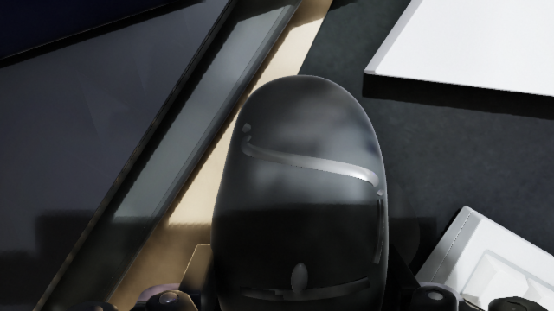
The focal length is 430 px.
Q: The black computer mouse located at (290,240) — depth in centimeters?
A: 13.4
Q: I need the actual distance from the black computer mouse located at (290,240) to the point at (284,133), not the on-screen one. Use centimeters.
A: 3.4
Q: What depth does the camera see the point at (268,31) at in centimeters?
A: 14.6
Q: Quick one: depth of the point at (11,52) in centimeters?
A: 12.6
Q: The point at (395,161) from the point at (105,217), distance in centimeters?
A: 11.0
Q: Has the point at (476,109) got more than 10 centimeters of space between it and the camera?
A: yep
Q: What is the depth value of the point at (105,217) in centimeters?
A: 15.8
Q: From the camera, how far is the point at (284,133) in centimeters?
A: 13.9
